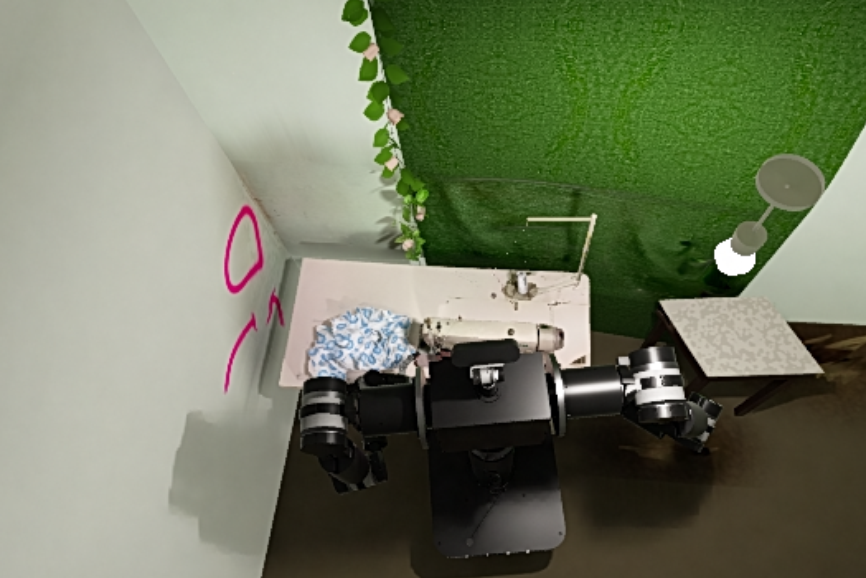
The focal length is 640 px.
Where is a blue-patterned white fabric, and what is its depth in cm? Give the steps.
Position in the image: (385, 329)
Edges: (308, 352), (409, 330)
Size in pixels = √((409 - 308)² + (352 - 330)²) = 103 px
Real size ≈ 41.1 cm
Depth = focal length · real size / size in pixels = 640 · 41.1 / 103 = 255.4 cm
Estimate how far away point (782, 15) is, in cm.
152.7
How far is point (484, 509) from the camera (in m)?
2.60
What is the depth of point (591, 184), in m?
2.17
